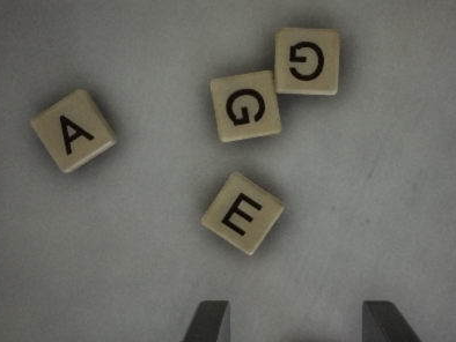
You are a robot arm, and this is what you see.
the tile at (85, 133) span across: 2.0 cm
